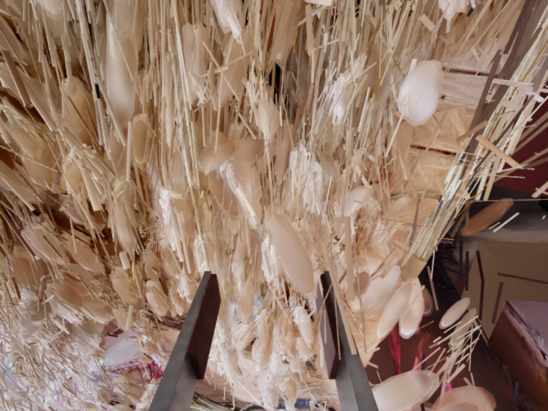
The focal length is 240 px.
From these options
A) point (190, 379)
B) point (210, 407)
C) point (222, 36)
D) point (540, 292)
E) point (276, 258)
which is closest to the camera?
point (190, 379)

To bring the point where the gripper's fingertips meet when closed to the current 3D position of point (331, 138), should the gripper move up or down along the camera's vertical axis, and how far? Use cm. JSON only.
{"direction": "up", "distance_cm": 8.6}

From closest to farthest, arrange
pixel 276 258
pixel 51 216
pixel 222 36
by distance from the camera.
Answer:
1. pixel 222 36
2. pixel 276 258
3. pixel 51 216

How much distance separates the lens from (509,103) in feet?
0.460

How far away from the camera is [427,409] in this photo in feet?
0.941

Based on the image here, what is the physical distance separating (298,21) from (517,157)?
0.363 meters

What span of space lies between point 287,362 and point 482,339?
38.1 cm

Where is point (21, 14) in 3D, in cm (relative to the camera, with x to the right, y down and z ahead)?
(-12.8, -9.7, 12.1)

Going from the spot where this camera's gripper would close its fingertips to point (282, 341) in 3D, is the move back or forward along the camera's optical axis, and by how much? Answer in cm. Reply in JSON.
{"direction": "forward", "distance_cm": 10.6}

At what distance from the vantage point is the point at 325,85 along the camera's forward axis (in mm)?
133

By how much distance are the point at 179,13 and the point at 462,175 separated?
0.649 feet

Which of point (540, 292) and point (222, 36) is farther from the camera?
point (540, 292)

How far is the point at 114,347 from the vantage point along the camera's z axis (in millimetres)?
349

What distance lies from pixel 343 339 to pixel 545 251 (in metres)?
0.884

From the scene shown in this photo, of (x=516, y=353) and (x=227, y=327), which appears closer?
(x=227, y=327)

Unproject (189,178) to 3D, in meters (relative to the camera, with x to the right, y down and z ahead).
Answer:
(-0.048, -0.016, 0.134)

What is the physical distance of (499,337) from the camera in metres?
0.435

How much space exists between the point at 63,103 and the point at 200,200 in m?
0.093

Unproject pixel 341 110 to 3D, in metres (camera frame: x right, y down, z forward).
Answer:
(0.036, -0.051, 0.126)

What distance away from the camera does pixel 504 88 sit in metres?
0.127

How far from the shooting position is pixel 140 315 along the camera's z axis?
1.109 feet

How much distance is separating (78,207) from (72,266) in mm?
69

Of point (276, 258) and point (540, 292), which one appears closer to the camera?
point (276, 258)

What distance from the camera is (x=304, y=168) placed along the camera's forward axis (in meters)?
0.146

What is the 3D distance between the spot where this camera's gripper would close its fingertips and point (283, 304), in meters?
0.114

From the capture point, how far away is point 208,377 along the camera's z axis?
39.0 centimetres

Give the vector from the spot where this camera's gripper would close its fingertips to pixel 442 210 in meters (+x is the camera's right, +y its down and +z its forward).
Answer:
(0.134, -0.043, 0.048)
